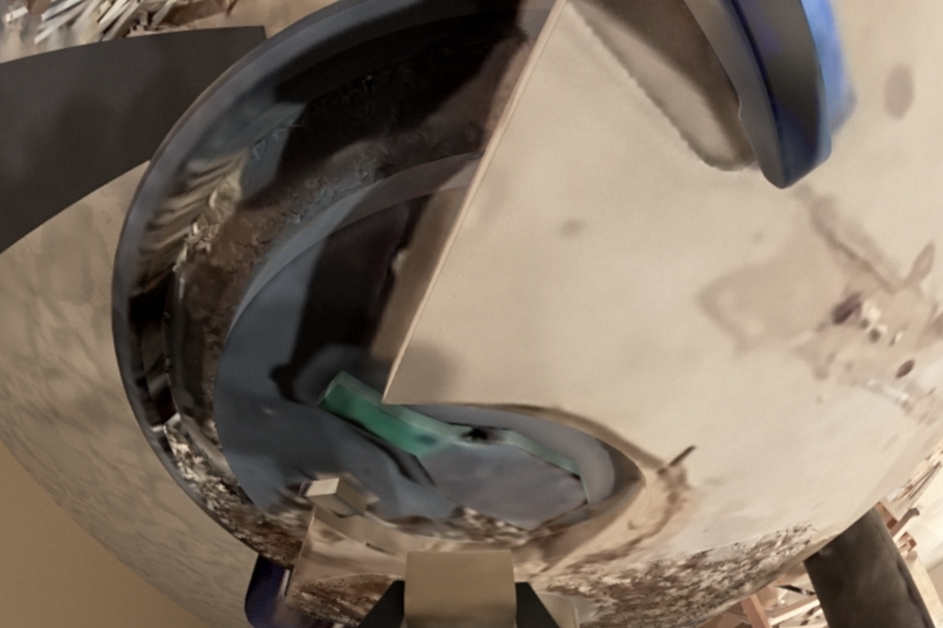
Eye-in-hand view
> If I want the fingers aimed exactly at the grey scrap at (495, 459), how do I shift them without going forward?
Slide 11 mm to the right and 13 mm up.
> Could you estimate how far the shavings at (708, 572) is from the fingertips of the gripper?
156 mm from the fingertips.
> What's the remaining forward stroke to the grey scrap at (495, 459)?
41 mm in the pointing direction.
